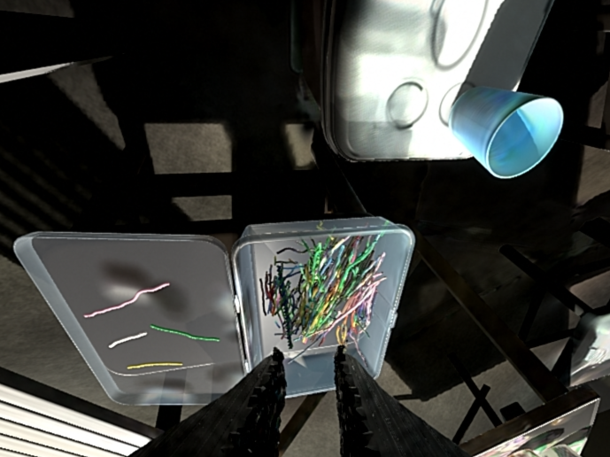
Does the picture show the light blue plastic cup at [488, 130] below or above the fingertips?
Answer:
above
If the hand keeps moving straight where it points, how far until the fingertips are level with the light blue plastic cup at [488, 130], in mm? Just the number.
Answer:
226
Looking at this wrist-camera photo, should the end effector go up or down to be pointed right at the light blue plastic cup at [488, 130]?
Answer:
up
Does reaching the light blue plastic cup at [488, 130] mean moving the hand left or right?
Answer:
right
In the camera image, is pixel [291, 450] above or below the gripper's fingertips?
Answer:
below
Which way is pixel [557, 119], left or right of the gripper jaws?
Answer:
right
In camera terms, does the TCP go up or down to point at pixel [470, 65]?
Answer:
up
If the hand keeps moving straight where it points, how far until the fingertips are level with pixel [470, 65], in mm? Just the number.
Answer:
291
